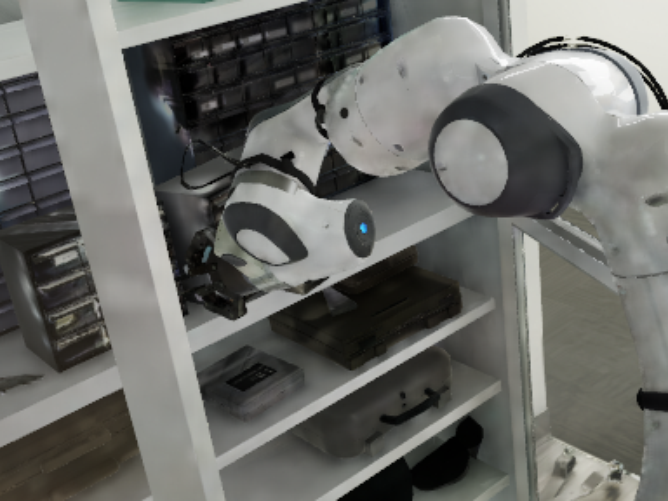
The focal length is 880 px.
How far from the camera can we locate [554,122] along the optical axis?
655mm

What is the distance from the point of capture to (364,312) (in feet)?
5.64

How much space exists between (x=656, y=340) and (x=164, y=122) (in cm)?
109.9

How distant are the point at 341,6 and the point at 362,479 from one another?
35.73 inches

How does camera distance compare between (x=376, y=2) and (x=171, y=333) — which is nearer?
(x=171, y=333)

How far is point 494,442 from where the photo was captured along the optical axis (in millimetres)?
2005

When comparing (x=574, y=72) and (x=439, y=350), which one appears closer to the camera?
(x=574, y=72)

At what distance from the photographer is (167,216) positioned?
1372 mm

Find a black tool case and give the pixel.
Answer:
(406, 307)

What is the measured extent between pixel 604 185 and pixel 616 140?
34 mm

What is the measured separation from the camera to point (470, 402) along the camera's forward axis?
186.0cm

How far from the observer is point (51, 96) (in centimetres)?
56.9

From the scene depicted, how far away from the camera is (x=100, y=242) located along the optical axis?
0.60 meters

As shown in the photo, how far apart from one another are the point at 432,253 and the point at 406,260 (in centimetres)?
10.0

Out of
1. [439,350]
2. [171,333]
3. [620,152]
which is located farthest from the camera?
[439,350]

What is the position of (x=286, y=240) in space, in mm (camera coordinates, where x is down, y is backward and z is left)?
(-11, -1001, 54)

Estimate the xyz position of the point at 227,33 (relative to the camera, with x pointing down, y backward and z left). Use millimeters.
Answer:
(-377, -1530, 186)

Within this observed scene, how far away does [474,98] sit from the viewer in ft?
2.18
